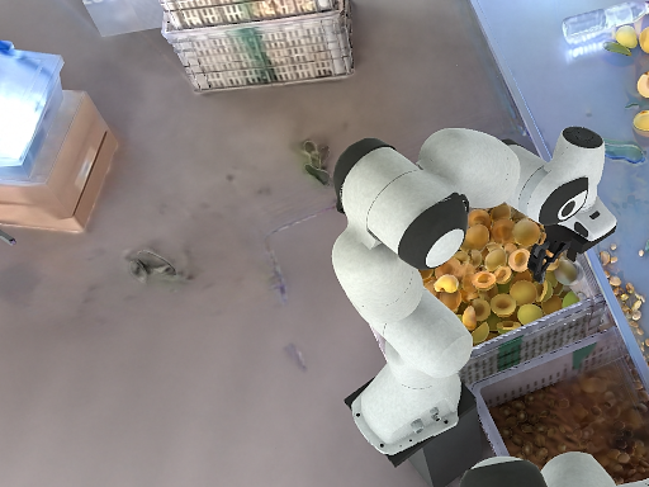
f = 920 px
[request] Which is more close to camera, the surface at 311,154 or the plastic crate seen at 604,348? Tell me briefly.
[reply] Going with the plastic crate seen at 604,348.
[request] From the camera's point of view, is the clear water bottle seen at 573,28 more than 1.2 meters away?
[reply] yes
[request] Give the depth of the surface at 228,58 relative to the camera. Measure in metres. Tell me briefly.
[reply] It's about 2.78 meters away.
[request] Between the clear water bottle seen at 573,28 and the surface at 541,161, what's the distance? Measure in metres. Tell me briefly.
[reply] It's about 0.78 meters.
[request] Next, the distance between the surface at 290,52 and the plastic crate seen at 604,348. Measure in metres. Tell me briefly.
[reply] Looks like 1.30 meters.
[request] Please report the distance between the lens and the surface at 520,272. Measure in metres. Tell me briefly.
[reply] It's about 2.18 meters away.
[request] The surface at 541,161 is how far from the camera? Measure in metres. Tell me briefly.
[reply] 1.56 meters, roughly.
[request] Tell me the depth offset from the surface at 635,174 to the surface at 290,52. Measure in metres. Tell me briefly.
[reply] Something like 0.73 meters.
